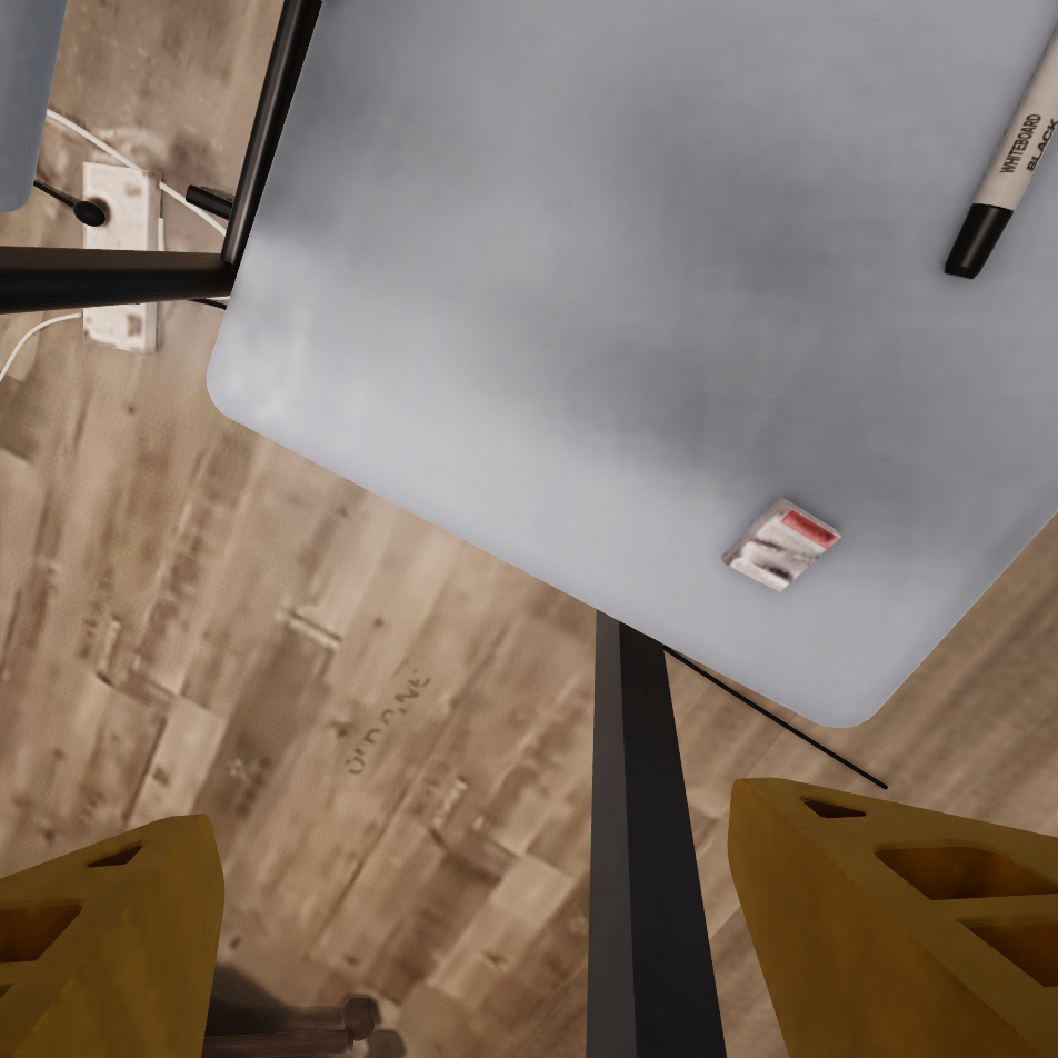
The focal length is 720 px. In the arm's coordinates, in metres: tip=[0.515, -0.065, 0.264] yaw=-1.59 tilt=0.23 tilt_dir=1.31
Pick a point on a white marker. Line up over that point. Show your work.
White marker: pixel (1041, 107)
Going straight down, the gripper lands at: (575, 391)
Offset right in the picture ≈ 0.194 m
Offset up in the picture ≈ 0.115 m
Picture right, in the arm's axes = (cos(yaw), sin(yaw)) = (cos(-1.59), sin(-1.59)) = (-0.019, -1.000)
Picture up, in the arm's axes = (-sin(yaw), cos(yaw)) = (1.000, -0.019)
Move = offset right × picture right + offset up × picture up = 0.194 × (-0.019, -1.000) + 0.115 × (1.000, -0.019) = (0.111, -0.196) m
Goal = tip + move = (0.515, -0.065) + (0.111, -0.196) = (0.626, -0.261) m
Distance to move = √(0.111² + (-0.196)²) = 0.225 m
Lined up before the move (within 0.02 m)? 0.225 ≥ 0.02, so no
